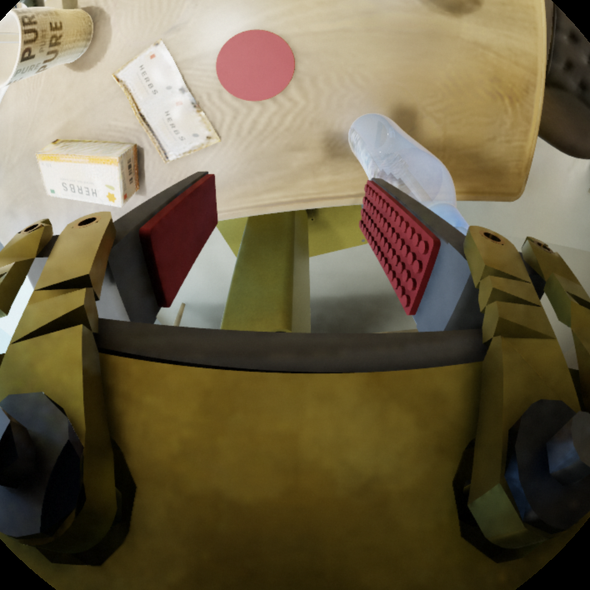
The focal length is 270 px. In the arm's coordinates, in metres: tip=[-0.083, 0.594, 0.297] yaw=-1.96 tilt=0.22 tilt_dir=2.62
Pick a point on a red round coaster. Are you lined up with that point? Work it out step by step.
Red round coaster: pixel (262, 72)
Going straight down, the gripper lands at: (295, 106)
Offset right in the image ≈ -0.039 m
Offset up in the image ≈ 0.041 m
Image right, in the arm's axes = (cos(yaw), sin(yaw)) = (cos(-1.96), sin(-1.96)) = (-0.379, -0.925)
Image up, in the arm's axes = (-sin(yaw), cos(yaw)) = (0.925, -0.379)
Move = offset right * image right + offset up * image up = -0.039 * (-0.379, -0.925) + 0.041 * (0.925, -0.379) = (0.053, 0.021) m
New position = tip + move = (-0.083, 0.594) + (0.053, 0.021) = (-0.030, 0.615) m
Length of the move = sqrt(0.053^2 + 0.021^2) = 0.057 m
Lined up (within 0.02 m)? 0.057 >= 0.02, so no
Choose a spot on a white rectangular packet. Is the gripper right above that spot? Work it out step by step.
White rectangular packet: pixel (144, 91)
Going straight down, the gripper lands at: (295, 106)
Offset right in the image ≈ -0.184 m
Offset up in the image ≈ 0.036 m
Image right, in the arm's axes = (cos(yaw), sin(yaw)) = (cos(-1.96), sin(-1.96)) = (-0.379, -0.925)
Image up, in the arm's axes = (-sin(yaw), cos(yaw)) = (0.925, -0.379)
Move = offset right * image right + offset up * image up = -0.184 * (-0.379, -0.925) + 0.036 * (0.925, -0.379) = (0.103, 0.157) m
New position = tip + move = (-0.083, 0.594) + (0.103, 0.157) = (0.020, 0.751) m
Length of the move = sqrt(0.103^2 + 0.157^2) = 0.188 m
Lined up (within 0.02 m)? 0.188 >= 0.02, so no
